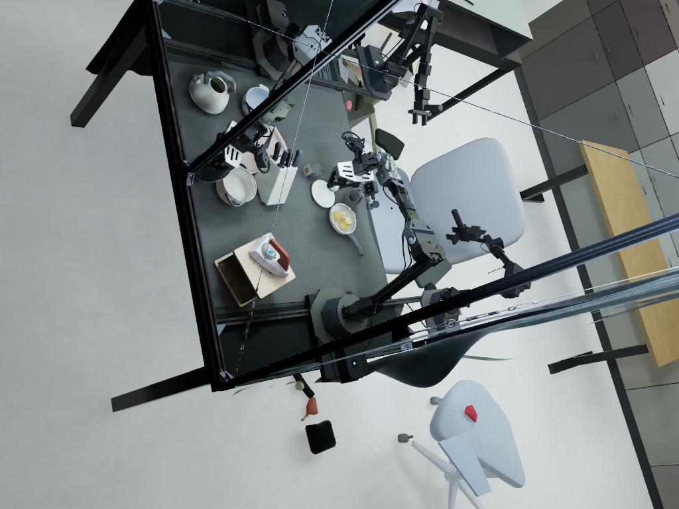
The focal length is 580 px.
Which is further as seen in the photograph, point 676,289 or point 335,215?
point 335,215

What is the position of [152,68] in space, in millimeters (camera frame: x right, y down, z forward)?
(-578, -576, 1808)

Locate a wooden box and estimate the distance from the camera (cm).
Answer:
(244, 280), 159.4 cm

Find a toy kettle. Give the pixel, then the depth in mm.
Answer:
[206, 87], 1736 mm

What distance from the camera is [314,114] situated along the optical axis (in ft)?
6.94

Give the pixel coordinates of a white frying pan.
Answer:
[347, 212]

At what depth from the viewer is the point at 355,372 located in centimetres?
176.1

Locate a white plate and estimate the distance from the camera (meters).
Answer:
[317,189], 2.004 meters

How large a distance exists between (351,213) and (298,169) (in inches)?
9.42

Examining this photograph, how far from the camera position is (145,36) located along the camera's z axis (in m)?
1.84

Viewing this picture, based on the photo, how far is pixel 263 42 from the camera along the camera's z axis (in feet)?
6.54

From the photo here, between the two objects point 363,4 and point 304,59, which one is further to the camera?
point 363,4

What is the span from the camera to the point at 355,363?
1.77m

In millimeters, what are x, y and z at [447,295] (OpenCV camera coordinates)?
(389, 147, 2104)

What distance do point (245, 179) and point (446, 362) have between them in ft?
2.64

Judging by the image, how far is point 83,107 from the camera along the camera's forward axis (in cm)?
220.5

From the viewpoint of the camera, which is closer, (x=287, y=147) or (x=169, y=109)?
(x=169, y=109)

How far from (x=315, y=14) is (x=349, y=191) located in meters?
0.67

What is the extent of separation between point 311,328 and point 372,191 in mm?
612

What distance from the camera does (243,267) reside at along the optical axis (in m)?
1.57

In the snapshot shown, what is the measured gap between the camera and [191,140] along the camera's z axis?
67.79 inches
